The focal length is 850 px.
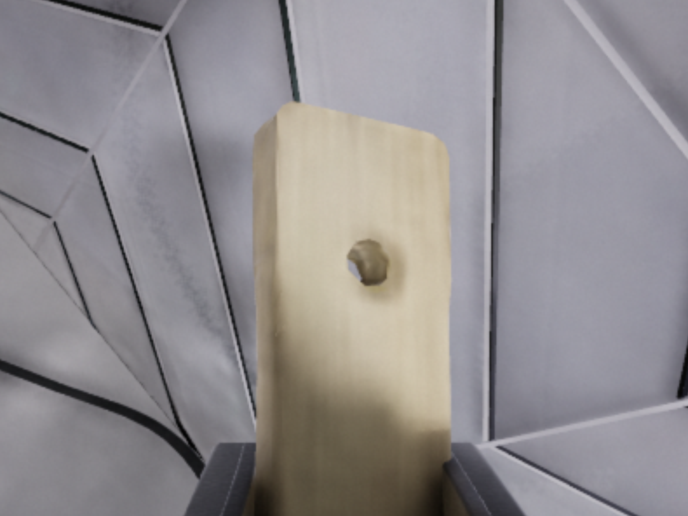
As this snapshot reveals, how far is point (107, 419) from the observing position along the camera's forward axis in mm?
383

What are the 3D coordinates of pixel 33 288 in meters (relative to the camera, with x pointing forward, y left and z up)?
(0.385, 0.142, -0.014)

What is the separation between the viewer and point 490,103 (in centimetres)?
17.9

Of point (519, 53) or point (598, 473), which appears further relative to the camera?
point (598, 473)

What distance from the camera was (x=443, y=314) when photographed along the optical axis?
103 millimetres

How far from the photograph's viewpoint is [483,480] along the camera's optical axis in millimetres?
92

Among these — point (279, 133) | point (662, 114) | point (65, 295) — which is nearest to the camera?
point (279, 133)

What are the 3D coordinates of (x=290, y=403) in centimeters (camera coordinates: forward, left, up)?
(9.1, 0.6, -1.6)

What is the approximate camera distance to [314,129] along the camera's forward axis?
0.102m

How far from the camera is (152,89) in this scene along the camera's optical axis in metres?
0.255

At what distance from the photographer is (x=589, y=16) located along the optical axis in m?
0.154

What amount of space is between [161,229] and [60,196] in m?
0.064

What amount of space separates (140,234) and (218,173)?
0.225 feet

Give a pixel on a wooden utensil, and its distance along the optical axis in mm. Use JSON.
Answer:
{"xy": [371, 394], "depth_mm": 96}

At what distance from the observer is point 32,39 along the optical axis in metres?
0.284

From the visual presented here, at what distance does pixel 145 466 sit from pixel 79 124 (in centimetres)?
16.7

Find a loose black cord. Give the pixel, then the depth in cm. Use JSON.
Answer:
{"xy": [91, 398], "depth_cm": 34.8}

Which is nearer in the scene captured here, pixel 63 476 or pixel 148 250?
pixel 148 250
